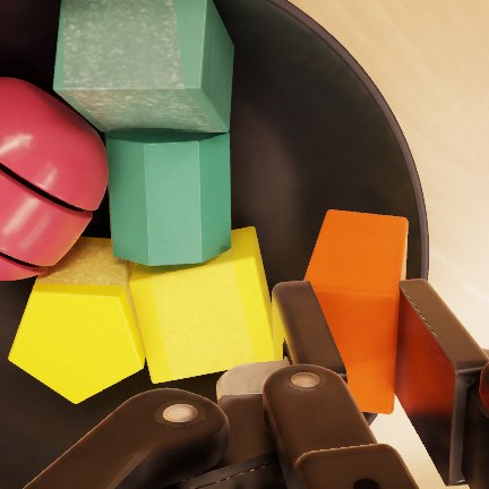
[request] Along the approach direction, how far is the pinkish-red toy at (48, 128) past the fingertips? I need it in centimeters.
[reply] 8.3 cm
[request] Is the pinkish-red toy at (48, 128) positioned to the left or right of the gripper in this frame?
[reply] left
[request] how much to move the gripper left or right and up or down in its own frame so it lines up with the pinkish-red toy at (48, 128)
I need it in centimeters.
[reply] left 6.6 cm, up 2.4 cm
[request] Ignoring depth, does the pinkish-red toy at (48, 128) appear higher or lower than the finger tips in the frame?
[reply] higher
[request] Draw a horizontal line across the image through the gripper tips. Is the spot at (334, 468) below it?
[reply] yes
